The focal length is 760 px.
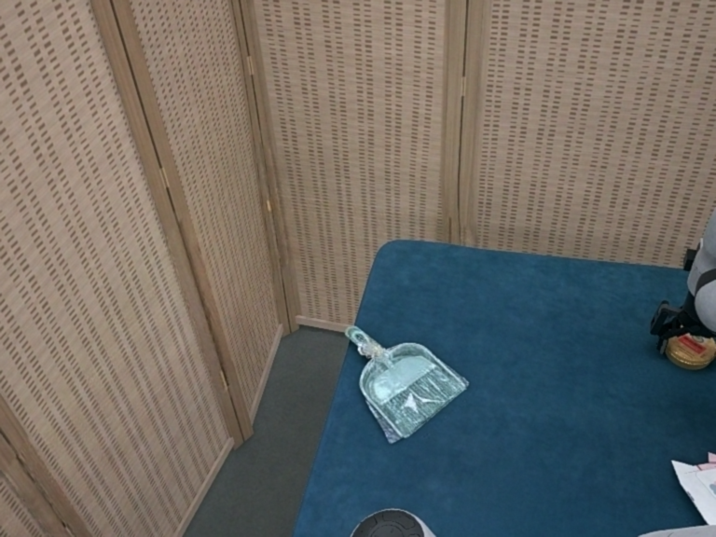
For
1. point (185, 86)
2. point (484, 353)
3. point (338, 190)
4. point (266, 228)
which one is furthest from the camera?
point (266, 228)

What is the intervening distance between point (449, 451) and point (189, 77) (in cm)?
83.5

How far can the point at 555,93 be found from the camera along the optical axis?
5.102 ft

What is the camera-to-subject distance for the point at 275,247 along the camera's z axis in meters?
2.057

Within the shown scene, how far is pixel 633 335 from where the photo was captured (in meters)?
1.305

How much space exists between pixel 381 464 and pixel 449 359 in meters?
0.230

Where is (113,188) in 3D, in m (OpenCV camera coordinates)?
(-0.417, -0.136, 1.299)

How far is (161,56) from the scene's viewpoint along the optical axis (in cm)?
132.7

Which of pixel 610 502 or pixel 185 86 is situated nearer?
pixel 610 502

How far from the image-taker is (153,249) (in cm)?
145.7

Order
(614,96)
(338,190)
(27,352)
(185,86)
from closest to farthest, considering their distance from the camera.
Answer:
(27,352)
(185,86)
(614,96)
(338,190)

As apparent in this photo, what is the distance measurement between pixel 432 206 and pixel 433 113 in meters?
0.264

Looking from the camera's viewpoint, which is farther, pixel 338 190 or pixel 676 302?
pixel 338 190

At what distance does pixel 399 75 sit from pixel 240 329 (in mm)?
736

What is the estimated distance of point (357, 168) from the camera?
1807 mm

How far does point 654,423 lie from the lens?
117.9cm

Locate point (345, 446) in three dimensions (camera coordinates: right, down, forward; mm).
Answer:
(-20, 275, 1181)

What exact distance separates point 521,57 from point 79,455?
1.132 m

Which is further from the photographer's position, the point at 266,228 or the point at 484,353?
the point at 266,228

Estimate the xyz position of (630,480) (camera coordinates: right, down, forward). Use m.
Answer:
(0.399, 0.310, 1.114)

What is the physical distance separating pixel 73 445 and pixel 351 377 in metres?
0.517

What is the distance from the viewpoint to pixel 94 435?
1.406 m

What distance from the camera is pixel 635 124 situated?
155.9 centimetres
